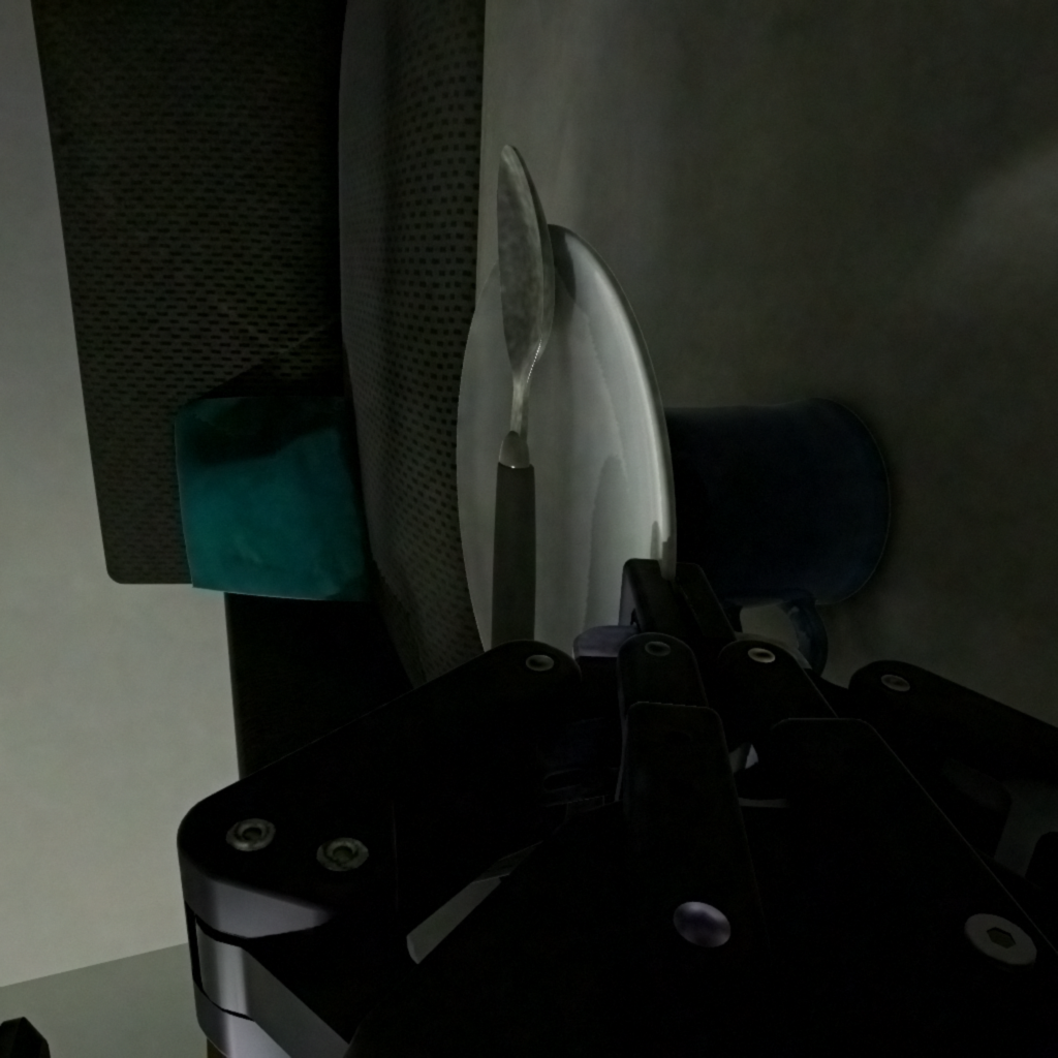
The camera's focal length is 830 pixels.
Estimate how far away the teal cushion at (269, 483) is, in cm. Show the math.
Actual span ≈ 24.4 cm
Endpoints: (261, 396), (280, 597)
Apparent span = sqrt((280 - 261)^2 + (597 - 396)^2) = 202 px
Distance from the camera = focal length * actual span / apparent span = 830 * 24.4 / 202 = 100.3 cm
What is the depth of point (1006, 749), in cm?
10.7
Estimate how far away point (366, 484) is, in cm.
93.9
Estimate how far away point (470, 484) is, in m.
0.28
